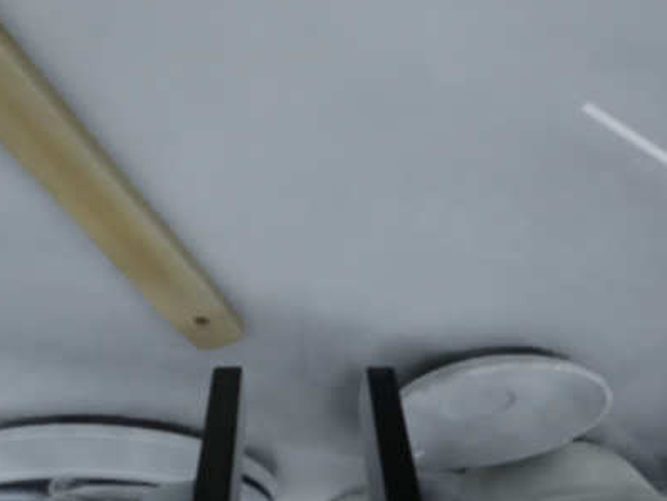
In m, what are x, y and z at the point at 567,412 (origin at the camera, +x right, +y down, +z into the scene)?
(0.127, 0.089, 0.258)

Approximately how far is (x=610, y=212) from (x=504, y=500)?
8.00 inches

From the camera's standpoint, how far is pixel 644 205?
167mm

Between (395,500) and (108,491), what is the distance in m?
0.210

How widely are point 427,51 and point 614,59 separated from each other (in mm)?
51

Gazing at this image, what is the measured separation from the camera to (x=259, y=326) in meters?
0.196

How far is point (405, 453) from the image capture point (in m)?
0.095

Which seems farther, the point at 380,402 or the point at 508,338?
the point at 508,338

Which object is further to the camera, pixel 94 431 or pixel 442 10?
pixel 94 431

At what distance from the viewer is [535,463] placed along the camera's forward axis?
0.293m

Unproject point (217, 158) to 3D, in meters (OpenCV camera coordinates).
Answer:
(-0.037, -0.028, 0.133)

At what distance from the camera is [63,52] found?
0.347ft

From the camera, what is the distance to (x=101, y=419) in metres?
0.244

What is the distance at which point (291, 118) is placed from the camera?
0.415 ft

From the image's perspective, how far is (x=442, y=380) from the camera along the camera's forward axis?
0.678 ft

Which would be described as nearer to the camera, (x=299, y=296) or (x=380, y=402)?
(x=380, y=402)

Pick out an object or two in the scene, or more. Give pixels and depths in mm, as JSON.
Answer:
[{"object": "wooden cooking spoon", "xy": [163, 271], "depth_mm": 153}, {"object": "small white dish", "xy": [518, 400], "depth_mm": 254}]

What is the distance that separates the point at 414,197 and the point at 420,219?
0.42 inches
